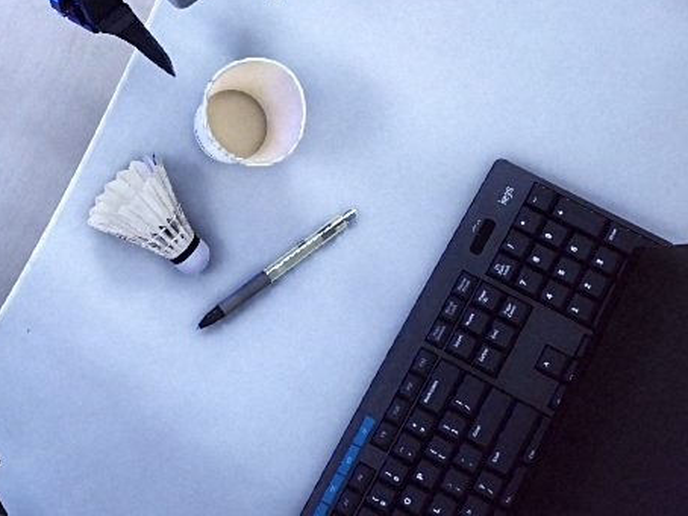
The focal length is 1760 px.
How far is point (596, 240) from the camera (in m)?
1.226
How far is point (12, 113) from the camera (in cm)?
127.4
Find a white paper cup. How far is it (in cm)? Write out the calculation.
Position in the image: (268, 129)
Endpoints: (197, 112), (305, 112)
Size in the image = 305 - 197 = 108 px
Actual size ≈ 7.5 cm
Depth = focal length · actual size / size in the image = 1760 · 7.5 / 108 = 122.2 cm
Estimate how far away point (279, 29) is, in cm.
125.3
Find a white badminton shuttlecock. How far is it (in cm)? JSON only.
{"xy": [143, 188], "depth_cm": 116.5}
